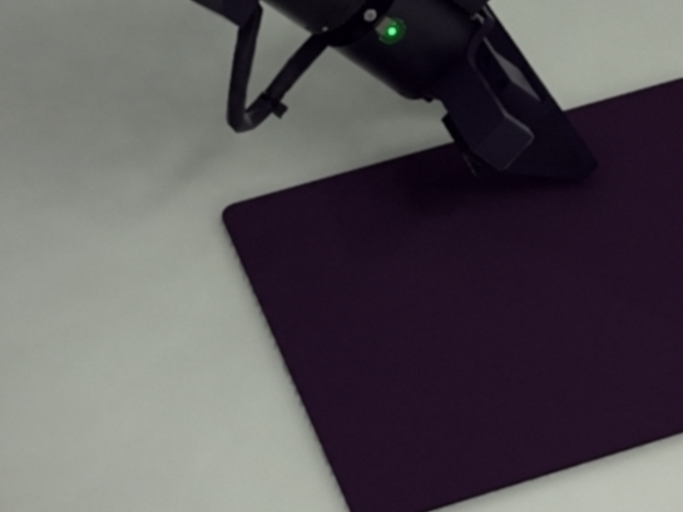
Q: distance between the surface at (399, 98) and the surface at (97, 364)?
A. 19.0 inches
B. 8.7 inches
B

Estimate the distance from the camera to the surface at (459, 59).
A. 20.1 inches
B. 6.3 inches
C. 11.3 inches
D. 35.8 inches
D

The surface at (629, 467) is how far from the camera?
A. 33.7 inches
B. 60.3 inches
A

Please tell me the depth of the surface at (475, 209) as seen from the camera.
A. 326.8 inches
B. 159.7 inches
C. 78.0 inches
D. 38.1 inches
D

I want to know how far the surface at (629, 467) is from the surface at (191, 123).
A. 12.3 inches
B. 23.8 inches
A

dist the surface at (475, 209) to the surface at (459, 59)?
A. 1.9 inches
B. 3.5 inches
B

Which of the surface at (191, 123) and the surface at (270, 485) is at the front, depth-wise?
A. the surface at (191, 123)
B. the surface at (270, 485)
B

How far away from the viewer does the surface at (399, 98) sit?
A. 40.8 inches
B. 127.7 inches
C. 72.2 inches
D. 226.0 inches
A

